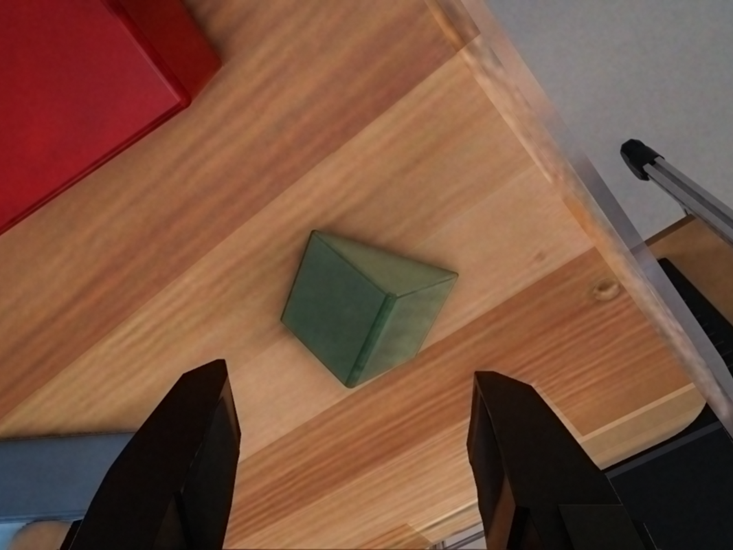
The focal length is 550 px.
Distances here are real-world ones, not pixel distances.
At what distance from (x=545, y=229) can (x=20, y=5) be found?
0.113 meters

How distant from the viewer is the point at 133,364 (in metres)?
0.154

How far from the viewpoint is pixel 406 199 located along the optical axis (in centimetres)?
13.0

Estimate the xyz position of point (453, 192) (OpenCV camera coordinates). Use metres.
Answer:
(0.020, -0.019, 0.130)

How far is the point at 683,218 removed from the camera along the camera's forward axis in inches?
22.23

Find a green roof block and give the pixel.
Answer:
[354,299]

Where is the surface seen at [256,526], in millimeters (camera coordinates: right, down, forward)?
(-39, 89, 196)

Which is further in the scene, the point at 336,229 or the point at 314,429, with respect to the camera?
the point at 314,429

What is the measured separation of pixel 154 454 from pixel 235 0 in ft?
0.279

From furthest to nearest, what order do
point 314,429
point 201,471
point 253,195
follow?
point 314,429 > point 253,195 > point 201,471

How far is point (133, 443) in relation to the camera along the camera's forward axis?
0.095 m

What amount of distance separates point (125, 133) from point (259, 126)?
3.5 cm

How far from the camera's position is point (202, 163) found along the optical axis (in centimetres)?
12.4

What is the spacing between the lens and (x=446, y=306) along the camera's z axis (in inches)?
5.79

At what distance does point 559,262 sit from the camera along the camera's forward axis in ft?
0.463

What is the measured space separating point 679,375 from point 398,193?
0.336ft

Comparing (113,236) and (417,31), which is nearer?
(417,31)

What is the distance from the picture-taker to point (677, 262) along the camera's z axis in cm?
58.1
